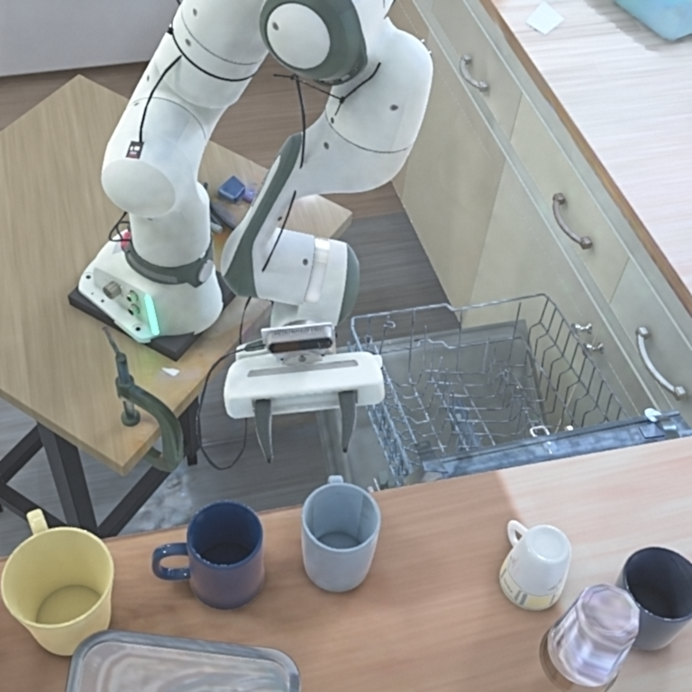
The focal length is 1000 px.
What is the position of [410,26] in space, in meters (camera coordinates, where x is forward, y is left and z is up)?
(2.413, -0.156, 0.774)

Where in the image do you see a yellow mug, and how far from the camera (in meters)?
[68, 584], 1.087 meters

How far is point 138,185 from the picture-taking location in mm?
1187

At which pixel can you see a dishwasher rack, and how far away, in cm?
[461, 428], 170.5 cm

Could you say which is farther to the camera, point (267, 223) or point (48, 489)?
point (48, 489)

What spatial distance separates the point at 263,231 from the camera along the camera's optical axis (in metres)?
1.25

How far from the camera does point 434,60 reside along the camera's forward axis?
2.30 m

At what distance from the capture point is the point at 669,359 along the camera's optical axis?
1.58 m

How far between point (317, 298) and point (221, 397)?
1134 mm

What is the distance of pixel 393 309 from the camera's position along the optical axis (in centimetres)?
261.9

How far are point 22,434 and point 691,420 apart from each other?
4.873 ft

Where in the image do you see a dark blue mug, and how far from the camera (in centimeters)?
(221, 537), 112.3 centimeters

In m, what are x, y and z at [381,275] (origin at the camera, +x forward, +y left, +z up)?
(2.694, -0.096, 0.191)

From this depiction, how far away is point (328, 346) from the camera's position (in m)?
1.26

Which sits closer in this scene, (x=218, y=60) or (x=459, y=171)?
(x=218, y=60)

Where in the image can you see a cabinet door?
[452, 182]

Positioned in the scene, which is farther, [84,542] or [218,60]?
[218,60]

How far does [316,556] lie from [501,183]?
1207 millimetres

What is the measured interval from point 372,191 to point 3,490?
4.499 feet

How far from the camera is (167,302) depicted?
4.750 feet

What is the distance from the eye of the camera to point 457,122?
2242 mm
